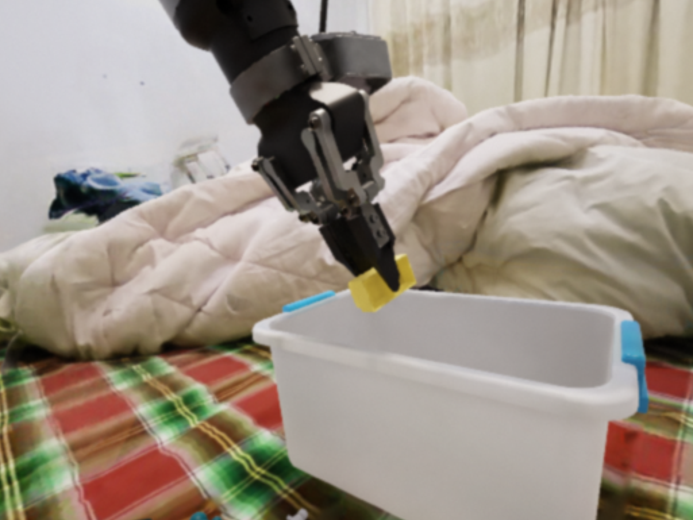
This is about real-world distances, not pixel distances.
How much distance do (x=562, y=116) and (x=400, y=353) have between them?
17.42 inches

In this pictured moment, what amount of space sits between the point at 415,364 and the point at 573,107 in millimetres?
552

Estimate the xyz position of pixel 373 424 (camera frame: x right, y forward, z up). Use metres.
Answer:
(0.019, 0.251, -0.114)

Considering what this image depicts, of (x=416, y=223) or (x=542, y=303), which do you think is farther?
(x=416, y=223)

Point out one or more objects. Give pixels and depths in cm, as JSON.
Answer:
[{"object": "white plastic bin", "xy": [426, 388], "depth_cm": 22.1}]

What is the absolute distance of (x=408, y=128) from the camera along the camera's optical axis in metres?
0.796

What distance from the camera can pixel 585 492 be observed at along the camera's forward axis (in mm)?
185

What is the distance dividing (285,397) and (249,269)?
325mm

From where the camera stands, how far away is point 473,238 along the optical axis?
57.7 centimetres

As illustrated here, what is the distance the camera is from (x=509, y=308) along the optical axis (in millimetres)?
336

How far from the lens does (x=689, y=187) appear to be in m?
0.443

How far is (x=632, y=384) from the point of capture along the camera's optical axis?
17.5cm

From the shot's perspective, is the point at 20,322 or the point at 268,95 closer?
the point at 268,95

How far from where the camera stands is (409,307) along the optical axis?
1.290ft

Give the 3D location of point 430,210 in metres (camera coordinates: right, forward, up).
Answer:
(0.130, 0.589, 0.077)

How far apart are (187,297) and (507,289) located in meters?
0.499

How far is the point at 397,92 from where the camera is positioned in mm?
762
